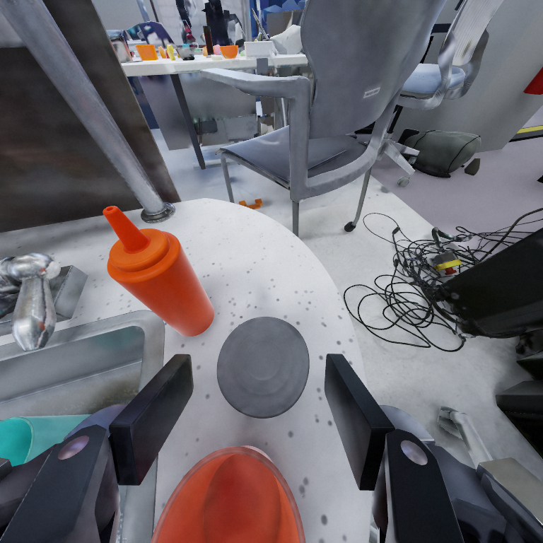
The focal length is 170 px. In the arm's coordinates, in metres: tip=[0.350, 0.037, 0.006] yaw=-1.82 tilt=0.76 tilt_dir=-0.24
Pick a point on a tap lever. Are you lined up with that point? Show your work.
Tap lever: pixel (40, 269)
Going straight down, the gripper lands at: (263, 373)
Offset right in the image ≈ -0.171 m
Offset up in the image ≈ 0.066 m
Image right, in the arm's axes = (cos(yaw), sin(yaw)) = (cos(-1.82), sin(-1.82)) = (-0.247, -0.969)
Image up, in the arm's axes = (-sin(yaw), cos(yaw)) = (0.969, -0.247)
Move = offset right × image right + offset up × image up = -0.171 × (-0.247, -0.969) + 0.066 × (0.969, -0.247) = (0.106, 0.149) m
Goal = tip + move = (0.350, 0.037) + (0.106, 0.149) = (0.456, 0.186) m
Length of the move = √(0.106² + 0.149²) = 0.183 m
Lined up (within 0.02 m)? 0.183 ≥ 0.02, so no
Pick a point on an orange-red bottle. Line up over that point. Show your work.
Orange-red bottle: pixel (185, 305)
Going straight down, the gripper lands at: (263, 373)
Offset right in the image ≈ -0.046 m
Offset up in the image ≈ 0.033 m
Image right, in the arm's axes = (cos(yaw), sin(yaw)) = (cos(-1.82), sin(-1.82)) = (-0.247, -0.969)
Image up, in the arm's axes = (-sin(yaw), cos(yaw)) = (0.969, -0.247)
Move = offset right × image right + offset up × image up = -0.046 × (-0.247, -0.969) + 0.033 × (0.969, -0.247) = (0.043, 0.036) m
Goal = tip + move = (0.350, 0.037) + (0.043, 0.036) = (0.393, 0.073) m
Length of the move = √(0.043² + 0.036²) = 0.056 m
Already lined up (within 0.02 m)? 0.056 ≥ 0.02, so no
